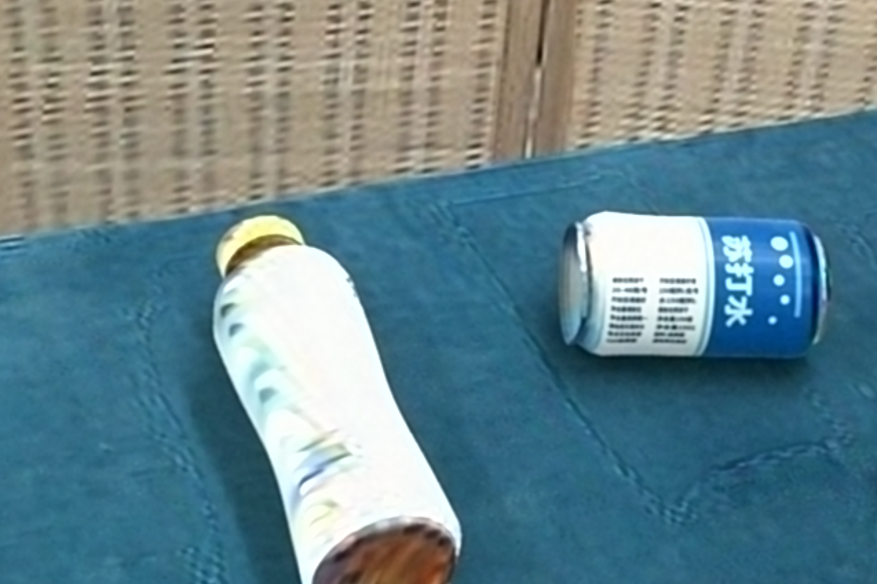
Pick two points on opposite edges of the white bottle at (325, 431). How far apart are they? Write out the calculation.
Physical size ≈ 5.7 cm
Opposite edges: (268, 452), (396, 406)
Size in the image = √((396 − 268)² + (452 − 406)²) = 136 px
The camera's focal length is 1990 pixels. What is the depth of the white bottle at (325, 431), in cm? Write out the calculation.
Depth = focal length × physical size / size in the image = 1990 × 5.7 / 136 = 83.4 cm
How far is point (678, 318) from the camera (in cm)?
92.5
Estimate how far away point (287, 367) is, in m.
0.84
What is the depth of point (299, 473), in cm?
80.8
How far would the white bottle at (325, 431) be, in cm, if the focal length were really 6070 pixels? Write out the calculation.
Depth = focal length × physical size / size in the image = 6070 × 5.7 / 136 = 254.4 cm
